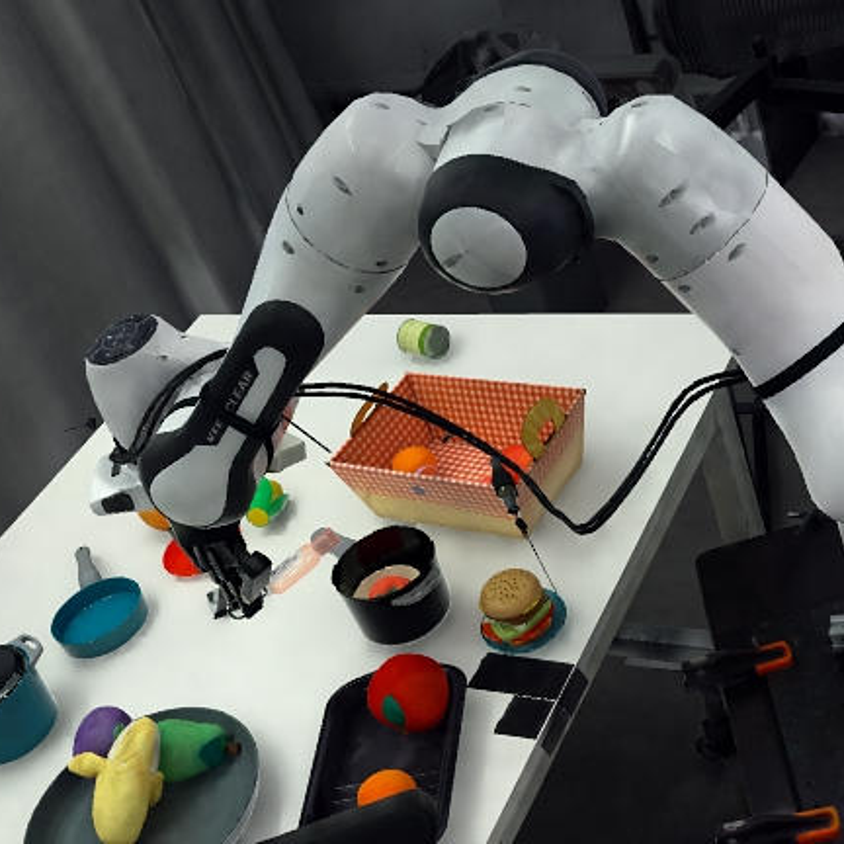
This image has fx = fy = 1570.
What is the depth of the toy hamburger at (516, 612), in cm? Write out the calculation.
Actual span ≈ 8.1 cm
Edge pixels: (516, 569), (516, 646)
Apparent span = 646 - 569 = 77 px
Depth = focal length * actual span / apparent span = 1570 * 8.1 / 77 = 165.2 cm
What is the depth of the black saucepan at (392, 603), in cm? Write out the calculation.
Actual span ≈ 13.6 cm
Edge pixels: (384, 527), (397, 646)
Apparent span = sqrt((397 - 384)^2 + (646 - 527)^2) = 120 px
Depth = focal length * actual span / apparent span = 1570 * 13.6 / 120 = 177.9 cm
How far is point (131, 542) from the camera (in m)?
2.00
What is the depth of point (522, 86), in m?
1.13
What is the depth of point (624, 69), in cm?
150.2
